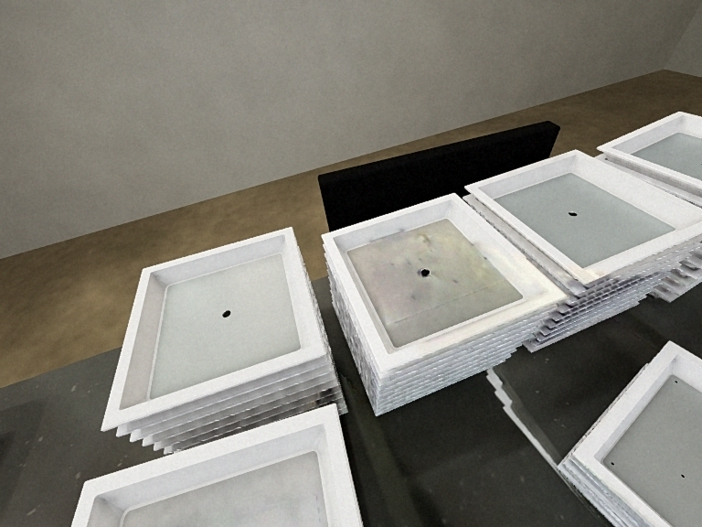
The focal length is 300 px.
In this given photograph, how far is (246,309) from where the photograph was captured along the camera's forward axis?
34.9 centimetres

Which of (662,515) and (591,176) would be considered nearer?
(662,515)

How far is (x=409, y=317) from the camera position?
31.8 cm

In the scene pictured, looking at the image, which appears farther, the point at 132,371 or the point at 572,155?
the point at 572,155

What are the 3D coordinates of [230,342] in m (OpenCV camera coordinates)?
(-0.130, 0.085, 0.321)

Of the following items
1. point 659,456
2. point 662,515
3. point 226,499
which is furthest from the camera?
point 659,456

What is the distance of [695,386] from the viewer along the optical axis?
1.118ft

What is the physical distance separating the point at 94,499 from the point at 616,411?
482 millimetres

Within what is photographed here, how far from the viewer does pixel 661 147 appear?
18.73 inches

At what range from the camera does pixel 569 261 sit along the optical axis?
319mm

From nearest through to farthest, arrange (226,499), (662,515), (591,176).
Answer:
1. (226,499)
2. (662,515)
3. (591,176)

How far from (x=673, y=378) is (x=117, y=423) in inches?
23.07

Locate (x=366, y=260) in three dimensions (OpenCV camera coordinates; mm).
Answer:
(21, -4, 382)

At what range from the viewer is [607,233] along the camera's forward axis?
0.366 m

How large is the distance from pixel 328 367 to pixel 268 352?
0.210ft

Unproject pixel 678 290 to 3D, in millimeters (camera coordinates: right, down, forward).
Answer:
(489, 40, 444)

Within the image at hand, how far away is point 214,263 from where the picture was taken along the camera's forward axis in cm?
39.7

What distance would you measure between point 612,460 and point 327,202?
443 mm

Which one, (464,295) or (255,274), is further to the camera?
(255,274)

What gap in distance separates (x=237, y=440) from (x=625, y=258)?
1.356 feet

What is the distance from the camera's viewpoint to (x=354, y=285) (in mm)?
329

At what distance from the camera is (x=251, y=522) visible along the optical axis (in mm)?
217

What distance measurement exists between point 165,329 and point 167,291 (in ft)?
0.204
